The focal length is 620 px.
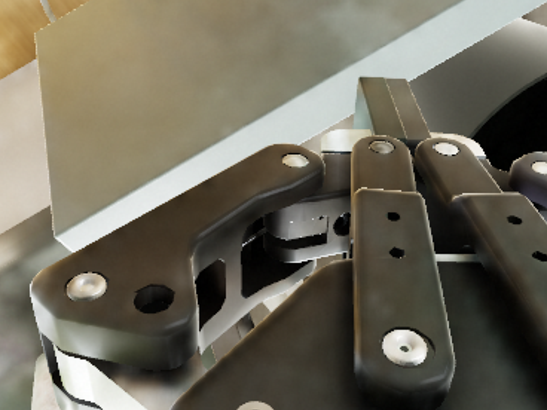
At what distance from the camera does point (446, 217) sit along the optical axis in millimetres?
110

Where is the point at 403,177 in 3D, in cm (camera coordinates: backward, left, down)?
(-11.4, -2.4, -0.5)

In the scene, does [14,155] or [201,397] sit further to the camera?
[14,155]

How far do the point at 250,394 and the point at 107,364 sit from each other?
23mm

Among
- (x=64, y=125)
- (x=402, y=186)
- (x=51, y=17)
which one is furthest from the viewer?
(x=51, y=17)

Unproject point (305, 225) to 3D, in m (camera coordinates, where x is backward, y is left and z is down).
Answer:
(-0.122, -0.006, 0.004)

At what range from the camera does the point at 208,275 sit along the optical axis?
4.42 inches

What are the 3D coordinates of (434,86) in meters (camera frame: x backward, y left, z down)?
(-0.318, -0.084, -0.062)

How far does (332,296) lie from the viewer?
9.1 cm

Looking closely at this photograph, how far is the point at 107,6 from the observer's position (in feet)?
0.941

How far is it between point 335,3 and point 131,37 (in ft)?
0.304

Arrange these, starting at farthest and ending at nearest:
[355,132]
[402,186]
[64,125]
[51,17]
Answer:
1. [51,17]
2. [64,125]
3. [355,132]
4. [402,186]

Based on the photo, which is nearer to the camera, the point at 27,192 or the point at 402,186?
the point at 402,186

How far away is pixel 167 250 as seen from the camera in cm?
9.5

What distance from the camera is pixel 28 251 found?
0.660 m

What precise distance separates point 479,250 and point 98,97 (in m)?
0.182

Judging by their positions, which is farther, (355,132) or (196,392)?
(355,132)

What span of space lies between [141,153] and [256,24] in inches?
2.59

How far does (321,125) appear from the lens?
0.670 feet

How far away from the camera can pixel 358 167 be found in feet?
0.382

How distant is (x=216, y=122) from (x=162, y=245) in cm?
11.1

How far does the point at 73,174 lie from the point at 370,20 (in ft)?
0.375

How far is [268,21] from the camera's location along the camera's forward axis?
225mm
